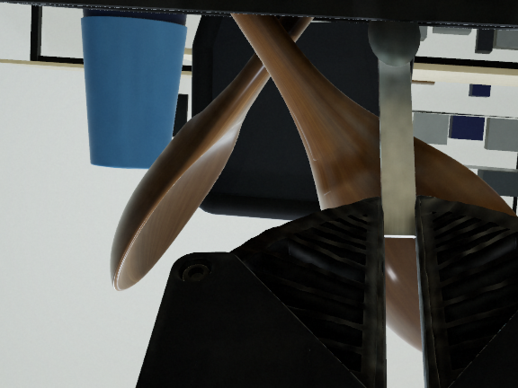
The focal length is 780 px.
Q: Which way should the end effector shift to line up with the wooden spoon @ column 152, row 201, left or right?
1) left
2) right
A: 1)
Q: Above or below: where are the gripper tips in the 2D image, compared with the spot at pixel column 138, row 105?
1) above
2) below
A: 2)
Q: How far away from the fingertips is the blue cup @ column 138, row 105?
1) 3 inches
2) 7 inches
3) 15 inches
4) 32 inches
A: 3)
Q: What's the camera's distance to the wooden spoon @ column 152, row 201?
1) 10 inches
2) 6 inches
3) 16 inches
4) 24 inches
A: 1)
